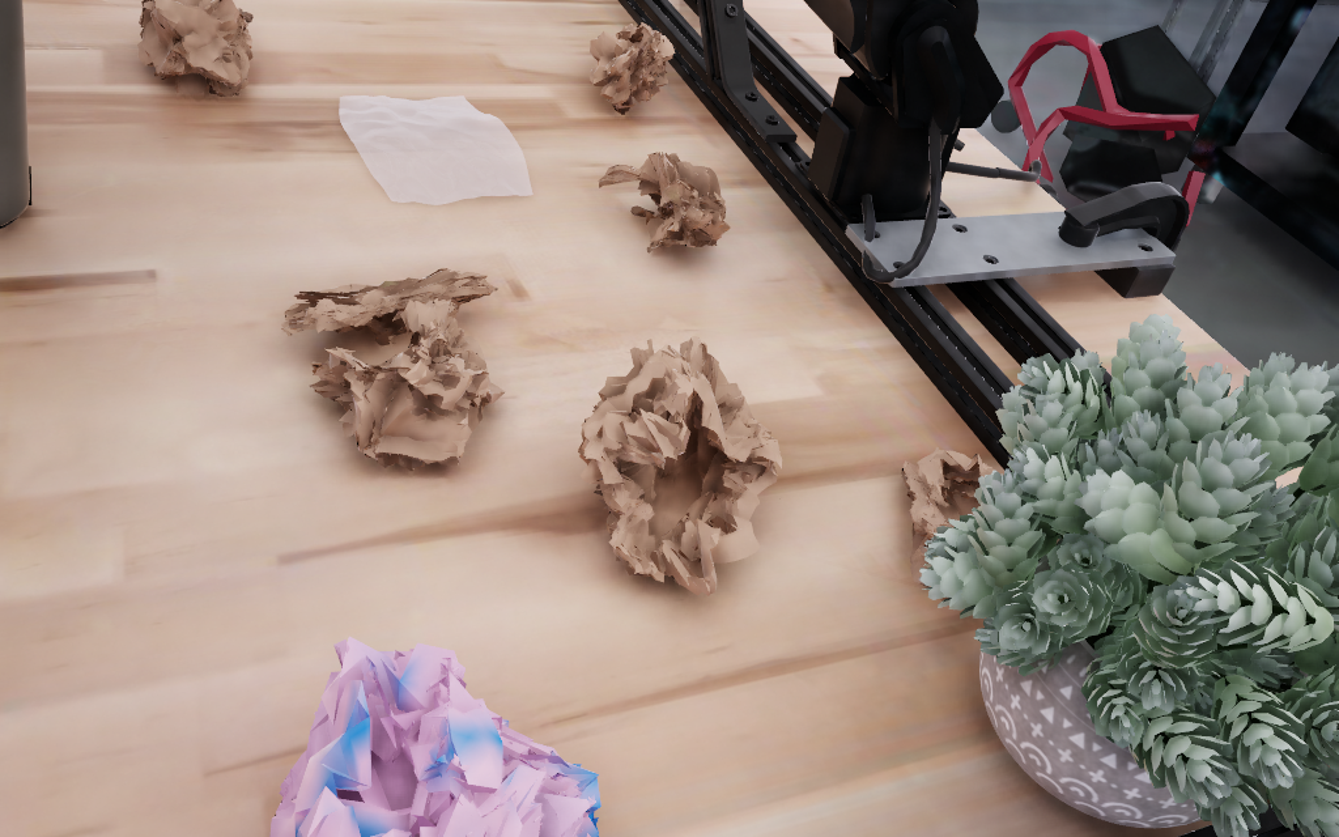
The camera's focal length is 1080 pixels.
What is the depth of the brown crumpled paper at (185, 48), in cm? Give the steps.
Real size ≈ 5.9 cm
Opposite edges: (138, 48), (250, 48)
Apparent size = 250 - 138 = 112 px
Depth = focal length · real size / apparent size = 1080 · 5.9 / 112 = 56.9 cm
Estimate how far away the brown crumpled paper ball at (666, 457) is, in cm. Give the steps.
Real size ≈ 8.1 cm
Opposite edges: (608, 376), (739, 559)
Apparent size = √((739 - 608)² + (559 - 376)²) = 225 px
Depth = focal length · real size / apparent size = 1080 · 8.1 / 225 = 38.9 cm
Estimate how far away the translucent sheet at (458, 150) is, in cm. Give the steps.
Real size ≈ 8.6 cm
Opposite edges: (357, 150), (521, 150)
Apparent size = 521 - 357 = 164 px
Depth = focal length · real size / apparent size = 1080 · 8.6 / 164 = 56.6 cm
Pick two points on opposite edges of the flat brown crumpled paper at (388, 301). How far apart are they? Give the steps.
Real size ≈ 2.4 cm
Opposite edges: (385, 281), (394, 334)
Apparent size = √((394 - 385)² + (334 - 281)²) = 54 px
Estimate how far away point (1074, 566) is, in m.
0.288
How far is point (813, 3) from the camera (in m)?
0.529
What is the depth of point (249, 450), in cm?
40.1
